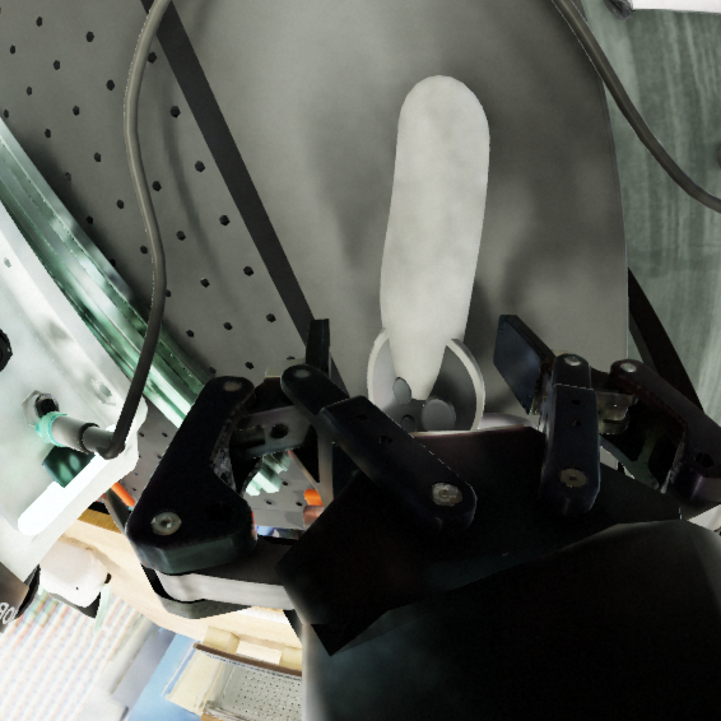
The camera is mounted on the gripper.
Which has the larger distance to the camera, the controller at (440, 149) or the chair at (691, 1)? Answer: chair
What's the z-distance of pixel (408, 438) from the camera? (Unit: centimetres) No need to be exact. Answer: 9
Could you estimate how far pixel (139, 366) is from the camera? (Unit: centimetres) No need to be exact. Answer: 15
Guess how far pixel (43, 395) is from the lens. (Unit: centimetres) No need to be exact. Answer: 16
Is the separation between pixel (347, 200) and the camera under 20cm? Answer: Yes.
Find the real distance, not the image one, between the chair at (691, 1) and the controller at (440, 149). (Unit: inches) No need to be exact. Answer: 31
